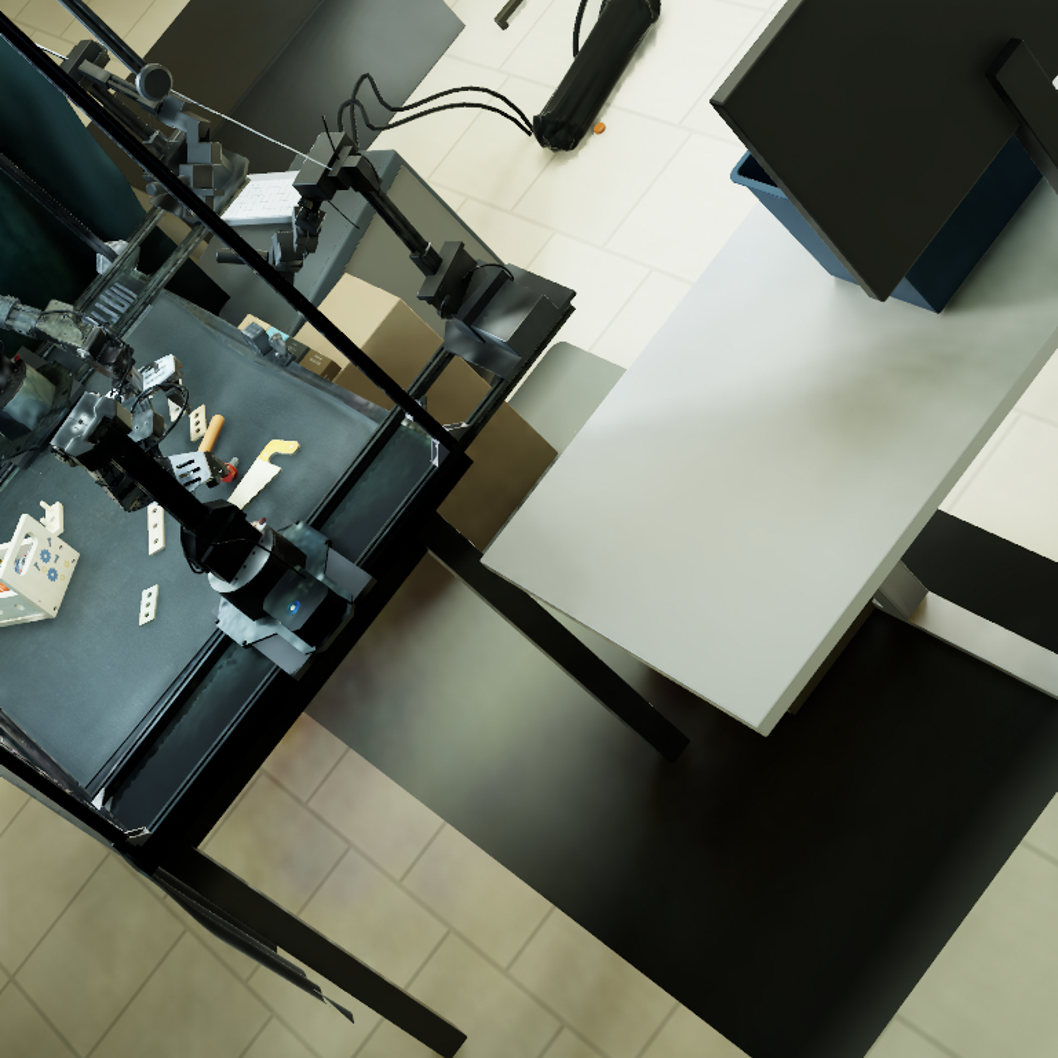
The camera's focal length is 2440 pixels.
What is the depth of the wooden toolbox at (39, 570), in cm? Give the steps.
Actual span: about 15.8 cm
Opposite edges: (39, 523), (39, 619)
Span in pixels = 619 - 523 = 96 px
Depth = focal length * actual span / span in pixels = 2440 * 15.8 / 96 = 401.6 cm
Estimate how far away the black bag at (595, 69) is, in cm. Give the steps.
Actual span: about 10.6 cm
Opposite edges: (575, 57), (617, 83)
Span in pixels = sqrt((617 - 575)^2 + (83 - 57)^2) = 49 px
Depth = focal length * actual span / span in pixels = 2440 * 10.6 / 49 = 527.8 cm
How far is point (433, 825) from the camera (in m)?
4.333
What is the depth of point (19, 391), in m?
4.287
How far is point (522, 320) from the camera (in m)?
3.569
